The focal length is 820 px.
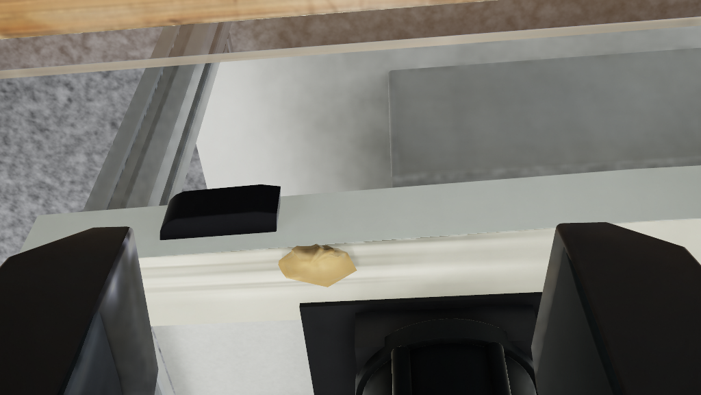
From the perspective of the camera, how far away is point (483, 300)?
397 mm

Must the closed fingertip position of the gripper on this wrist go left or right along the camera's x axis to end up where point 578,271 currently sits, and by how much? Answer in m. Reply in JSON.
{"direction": "right", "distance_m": 0.022}

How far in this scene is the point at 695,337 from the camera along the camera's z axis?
70 millimetres

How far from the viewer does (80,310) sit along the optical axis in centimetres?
7.4

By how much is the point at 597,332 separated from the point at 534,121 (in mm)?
565

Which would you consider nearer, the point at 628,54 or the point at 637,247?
the point at 637,247

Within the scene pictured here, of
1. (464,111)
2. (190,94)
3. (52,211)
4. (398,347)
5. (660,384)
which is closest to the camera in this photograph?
(660,384)

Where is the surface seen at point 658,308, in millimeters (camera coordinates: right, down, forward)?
(27, 10, 73)

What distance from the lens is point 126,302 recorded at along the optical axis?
0.083 meters

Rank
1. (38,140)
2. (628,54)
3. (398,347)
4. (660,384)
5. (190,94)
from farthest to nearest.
1. (38,140)
2. (628,54)
3. (190,94)
4. (398,347)
5. (660,384)

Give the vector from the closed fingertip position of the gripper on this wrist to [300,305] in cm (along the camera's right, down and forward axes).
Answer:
(-2.4, 4.0, 31.2)

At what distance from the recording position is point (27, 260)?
0.260 feet

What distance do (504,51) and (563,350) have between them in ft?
2.090

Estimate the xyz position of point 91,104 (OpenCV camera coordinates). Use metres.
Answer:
(-0.301, -0.108, 0.958)

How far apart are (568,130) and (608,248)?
54.6 centimetres

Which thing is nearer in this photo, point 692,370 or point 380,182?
point 692,370

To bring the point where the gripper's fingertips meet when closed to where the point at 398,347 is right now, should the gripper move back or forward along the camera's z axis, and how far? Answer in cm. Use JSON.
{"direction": "forward", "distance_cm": 28.4}

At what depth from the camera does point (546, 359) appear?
0.293 feet

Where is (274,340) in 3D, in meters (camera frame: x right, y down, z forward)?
(-0.044, 0.083, 0.481)

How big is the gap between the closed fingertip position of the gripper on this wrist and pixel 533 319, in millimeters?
315

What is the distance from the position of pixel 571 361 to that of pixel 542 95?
59.2 cm

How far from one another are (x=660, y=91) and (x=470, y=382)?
37.5 cm

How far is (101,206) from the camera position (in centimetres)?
48.4

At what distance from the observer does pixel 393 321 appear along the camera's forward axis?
397mm

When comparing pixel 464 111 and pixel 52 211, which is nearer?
pixel 464 111

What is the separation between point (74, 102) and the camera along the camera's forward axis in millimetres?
957
